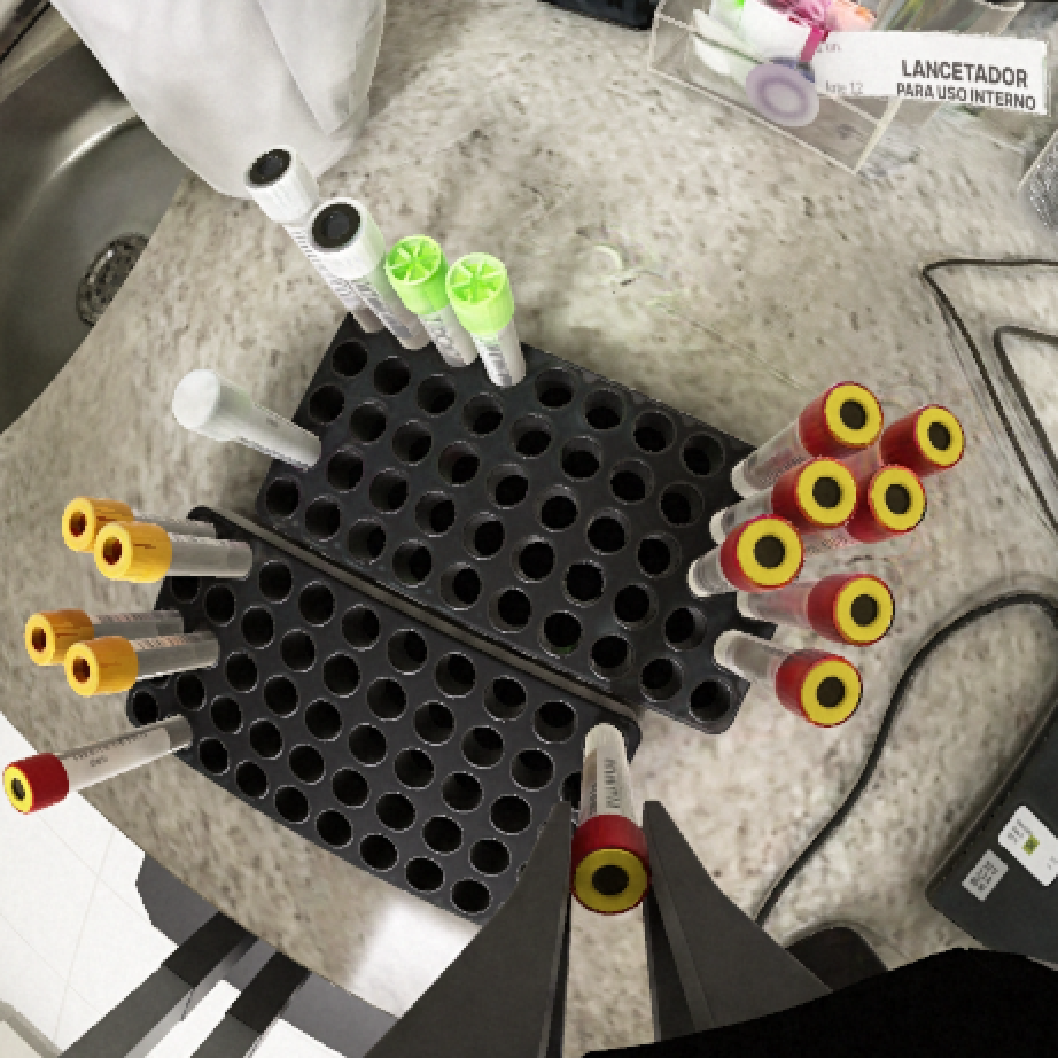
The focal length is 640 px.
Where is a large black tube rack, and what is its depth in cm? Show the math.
Pixel: (492, 478)
Endpoints: (483, 633), (601, 376)
Size in pixels = sqrt((601 - 483)^2 + (633 - 376)^2) = 283 px
Physical size ≈ 9.3 cm
Depth = focal length * physical size / size in pixels = 640 * 9.3 / 283 = 21.0 cm
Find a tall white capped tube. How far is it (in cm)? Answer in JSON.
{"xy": [331, 228], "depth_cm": 12.5}
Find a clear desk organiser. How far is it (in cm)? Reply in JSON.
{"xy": [829, 113], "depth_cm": 20.8}
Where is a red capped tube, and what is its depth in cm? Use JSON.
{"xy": [35, 783], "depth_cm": 11.7}
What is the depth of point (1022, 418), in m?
0.230
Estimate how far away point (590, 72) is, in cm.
23.8
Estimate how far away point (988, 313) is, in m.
0.232
